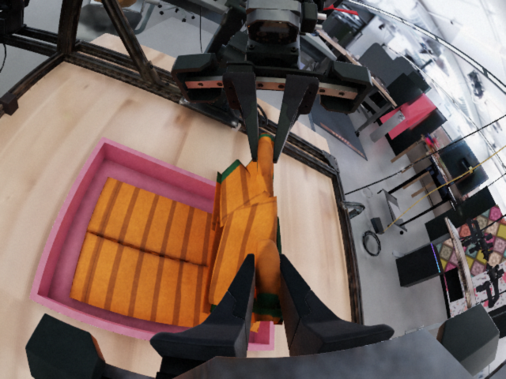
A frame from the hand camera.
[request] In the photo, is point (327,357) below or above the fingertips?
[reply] below
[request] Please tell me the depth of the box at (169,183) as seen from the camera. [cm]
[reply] 30.8cm
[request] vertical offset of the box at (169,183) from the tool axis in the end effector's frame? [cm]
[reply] 3.3cm down
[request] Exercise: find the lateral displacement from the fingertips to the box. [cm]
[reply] 12.9cm left
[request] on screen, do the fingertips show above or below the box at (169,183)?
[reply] below
